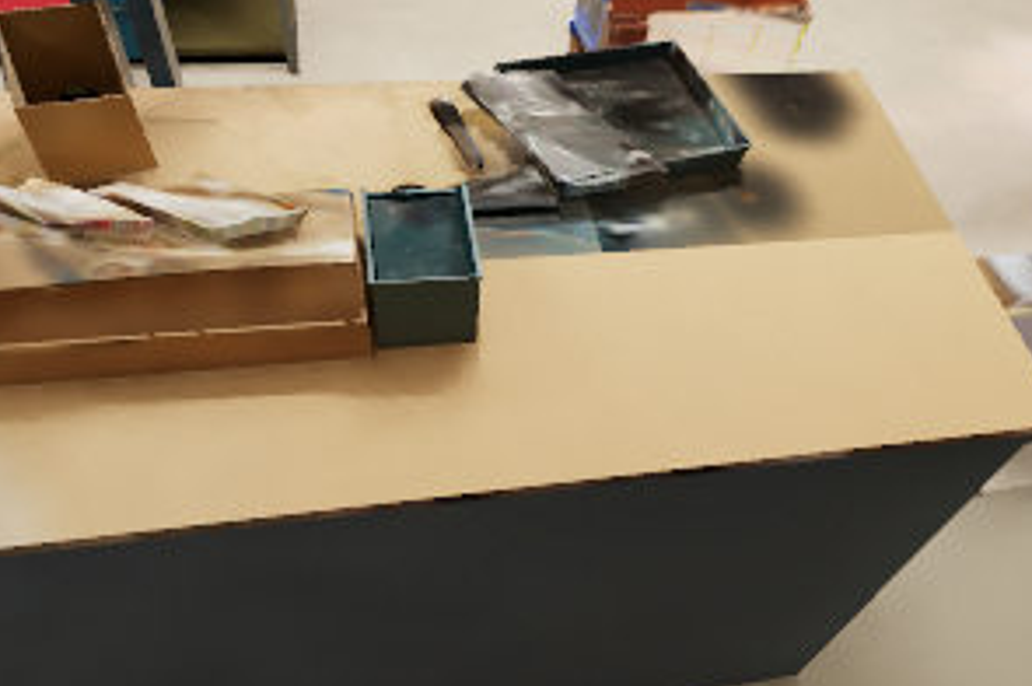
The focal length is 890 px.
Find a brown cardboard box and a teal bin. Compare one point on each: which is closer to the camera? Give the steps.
Brown cardboard box: pixel (50, 68), depth ≈ 121.3 cm
Teal bin: pixel (449, 320), depth ≈ 105.7 cm
Depths: 105.7 < 121.3
Closer to the camera: teal bin
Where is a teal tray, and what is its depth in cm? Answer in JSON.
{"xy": [680, 99], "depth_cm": 139.1}
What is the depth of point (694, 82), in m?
1.403
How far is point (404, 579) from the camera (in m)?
1.149
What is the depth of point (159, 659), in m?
1.205
